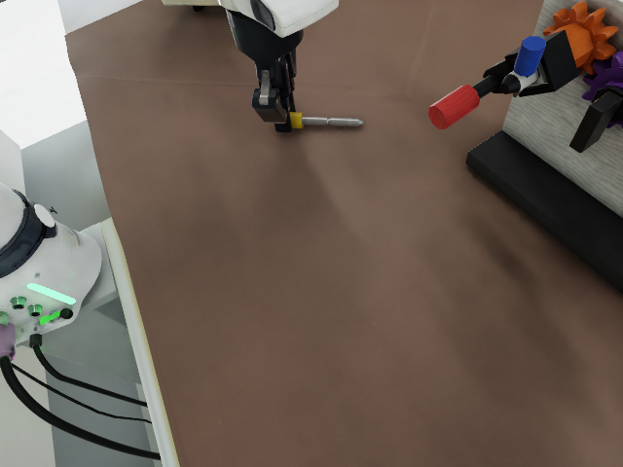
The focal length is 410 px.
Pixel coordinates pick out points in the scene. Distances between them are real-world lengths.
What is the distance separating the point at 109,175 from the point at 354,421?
445 millimetres

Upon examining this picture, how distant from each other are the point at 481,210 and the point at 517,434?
22.0 centimetres

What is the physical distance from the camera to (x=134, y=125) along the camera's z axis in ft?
2.001

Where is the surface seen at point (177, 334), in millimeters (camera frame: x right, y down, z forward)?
(-142, 107, 437)

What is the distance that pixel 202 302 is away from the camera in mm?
450

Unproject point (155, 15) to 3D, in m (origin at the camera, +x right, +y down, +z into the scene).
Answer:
(-0.285, -0.399, 0.751)

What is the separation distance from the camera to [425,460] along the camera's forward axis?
1.127 ft

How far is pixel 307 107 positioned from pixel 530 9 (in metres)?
0.355

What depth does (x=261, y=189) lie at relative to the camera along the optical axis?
0.513m

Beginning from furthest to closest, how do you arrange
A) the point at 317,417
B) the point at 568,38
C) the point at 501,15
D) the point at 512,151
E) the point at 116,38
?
the point at 116,38
the point at 501,15
the point at 512,151
the point at 317,417
the point at 568,38

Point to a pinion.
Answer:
(583, 47)

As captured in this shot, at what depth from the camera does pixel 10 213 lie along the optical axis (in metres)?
0.489

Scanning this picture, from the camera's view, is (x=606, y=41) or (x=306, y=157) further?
(x=306, y=157)

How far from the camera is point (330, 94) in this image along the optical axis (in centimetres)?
57.5

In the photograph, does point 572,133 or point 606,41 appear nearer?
point 606,41

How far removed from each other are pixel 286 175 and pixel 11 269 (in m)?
0.359

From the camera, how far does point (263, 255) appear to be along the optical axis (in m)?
0.466

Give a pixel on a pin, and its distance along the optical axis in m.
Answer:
[297,117], 0.535 m

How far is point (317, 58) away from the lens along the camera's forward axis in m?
0.617

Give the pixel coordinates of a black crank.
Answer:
(603, 112)

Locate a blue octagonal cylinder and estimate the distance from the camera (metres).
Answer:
(531, 52), 0.290 metres
